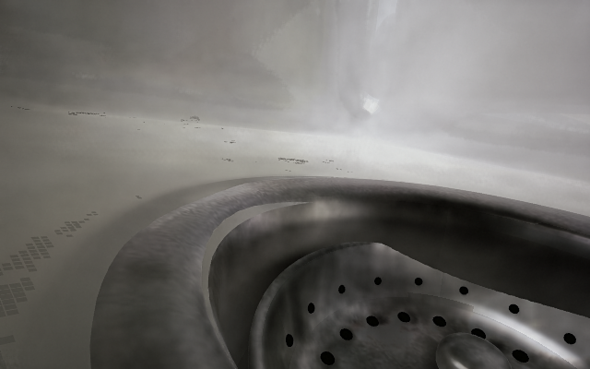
- What depth does the camera see the spot at pixel (x=155, y=166) at, in cm? Just the number.
= 8.1
- What is the distance between the spot at pixel (x=155, y=166) and the spot at pixel (x=572, y=109), measured point to point, in cm? Just the number.
= 22.5
- Is the camera closer to the spot at pixel (x=479, y=67) than to the spot at pixel (x=16, y=121)?
= no
- Out of the spot at pixel (x=471, y=184) and the spot at pixel (x=401, y=53), which is closer in?
= spot at pixel (x=471, y=184)
- How much distance separates the camera from the spot at pixel (x=572, y=109), in cm? Just the number.
= 19.3
- Guess how far the spot at pixel (x=501, y=90) is from the lens. [cm] Just the number.
= 22.8
- Tell me how far it is between the spot at pixel (x=479, y=67) and the spot at pixel (x=16, y=121). [cm] Just the number.
= 26.8
